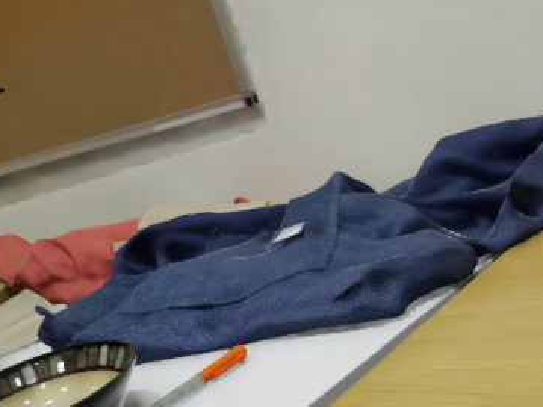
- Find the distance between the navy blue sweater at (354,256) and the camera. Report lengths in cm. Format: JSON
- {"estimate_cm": 101}
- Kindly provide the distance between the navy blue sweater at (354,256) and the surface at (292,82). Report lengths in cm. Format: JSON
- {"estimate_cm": 53}
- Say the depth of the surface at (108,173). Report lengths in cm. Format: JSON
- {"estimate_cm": 181}
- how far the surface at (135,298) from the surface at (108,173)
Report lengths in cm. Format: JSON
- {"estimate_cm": 73}
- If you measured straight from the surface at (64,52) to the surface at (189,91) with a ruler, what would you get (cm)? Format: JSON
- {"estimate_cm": 28}
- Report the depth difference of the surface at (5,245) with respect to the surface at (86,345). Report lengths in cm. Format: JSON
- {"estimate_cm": 58}
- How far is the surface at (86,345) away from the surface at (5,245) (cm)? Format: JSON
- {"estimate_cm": 63}
